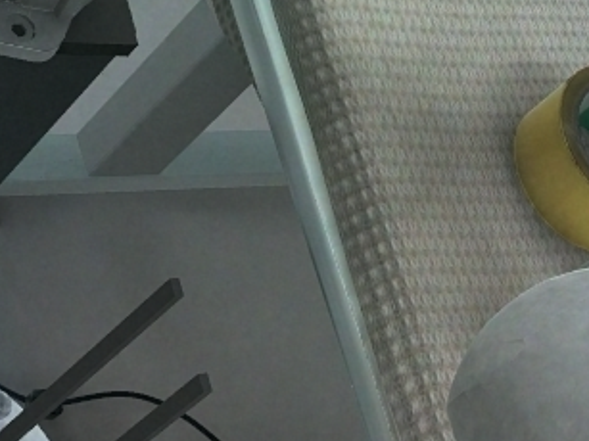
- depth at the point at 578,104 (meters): 1.25
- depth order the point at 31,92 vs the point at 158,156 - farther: point at 158,156
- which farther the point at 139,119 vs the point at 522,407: point at 139,119
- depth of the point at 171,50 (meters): 1.85
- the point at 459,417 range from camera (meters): 0.72
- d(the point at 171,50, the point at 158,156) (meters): 0.16
